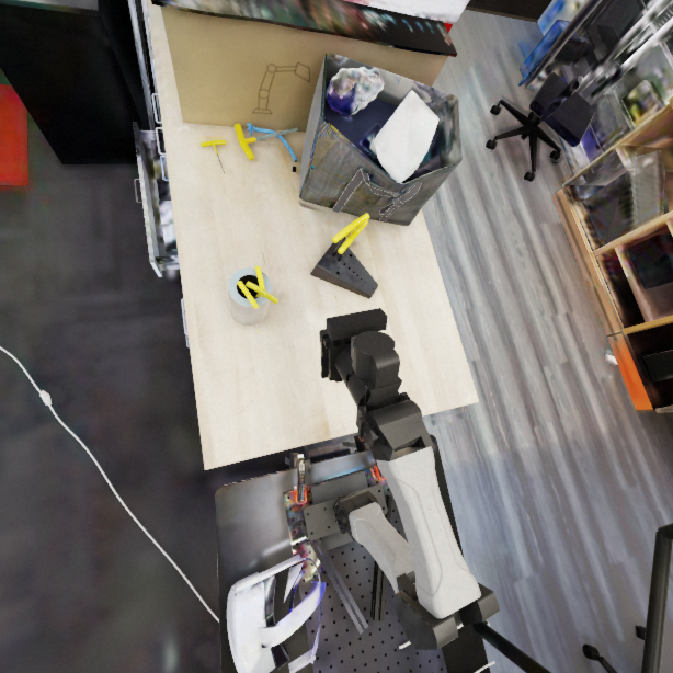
- the white sheet at x=394, y=145 depth estimate (meters): 0.873
- the spot at pixel x=177, y=105 ↔ the black stand at x=328, y=265 distance (meters): 0.698
- range offset the spot at pixel x=329, y=196 behind the dark grey fabric bag at x=352, y=84 (meters): 0.203
- the black stand at x=328, y=265 distance to camera (meters): 1.027
- camera range to the spot at pixel x=380, y=203 (meters): 1.001
- farther one between the spot at pixel x=204, y=669 and the spot at pixel x=298, y=360: spot at pixel x=204, y=669
- the spot at pixel x=177, y=105 depth (from camera) (meters): 1.081
